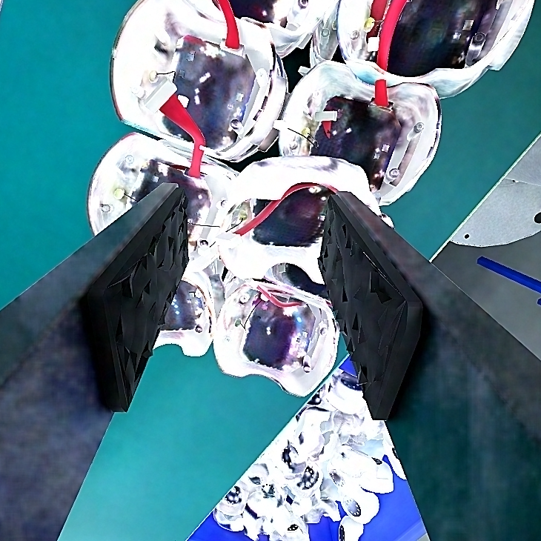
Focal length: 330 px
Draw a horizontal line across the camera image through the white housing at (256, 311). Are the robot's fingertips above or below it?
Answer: above
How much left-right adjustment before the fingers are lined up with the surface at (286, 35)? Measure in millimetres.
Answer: right: 15
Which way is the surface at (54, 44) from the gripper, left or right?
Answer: left
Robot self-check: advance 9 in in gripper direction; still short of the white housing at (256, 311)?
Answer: no
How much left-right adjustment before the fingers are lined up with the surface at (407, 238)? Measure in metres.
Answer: right: 0.142
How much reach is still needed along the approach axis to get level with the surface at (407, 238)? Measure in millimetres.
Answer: 199
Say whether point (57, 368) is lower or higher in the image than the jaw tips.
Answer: lower
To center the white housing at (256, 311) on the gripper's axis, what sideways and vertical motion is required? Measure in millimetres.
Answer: left: 1, down: 115
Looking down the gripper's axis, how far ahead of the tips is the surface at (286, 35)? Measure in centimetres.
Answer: 11.1
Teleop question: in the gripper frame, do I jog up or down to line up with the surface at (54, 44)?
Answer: up
